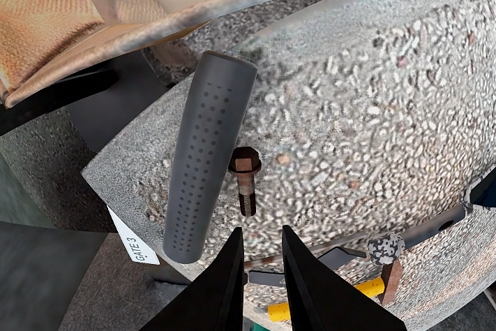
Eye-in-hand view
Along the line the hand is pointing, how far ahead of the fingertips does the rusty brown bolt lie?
2.4 centimetres
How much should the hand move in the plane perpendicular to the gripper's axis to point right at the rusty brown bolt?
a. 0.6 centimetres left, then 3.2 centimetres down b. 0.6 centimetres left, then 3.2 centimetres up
b.
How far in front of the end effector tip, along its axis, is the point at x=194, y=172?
1.0 centimetres
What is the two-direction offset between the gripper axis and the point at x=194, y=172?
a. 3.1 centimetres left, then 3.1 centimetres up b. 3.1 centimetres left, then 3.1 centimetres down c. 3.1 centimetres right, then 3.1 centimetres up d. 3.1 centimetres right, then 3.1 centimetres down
a.
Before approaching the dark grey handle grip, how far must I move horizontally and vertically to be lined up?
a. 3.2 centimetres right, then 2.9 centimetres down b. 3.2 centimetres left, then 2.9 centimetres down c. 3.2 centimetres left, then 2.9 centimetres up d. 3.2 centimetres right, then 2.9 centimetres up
c.
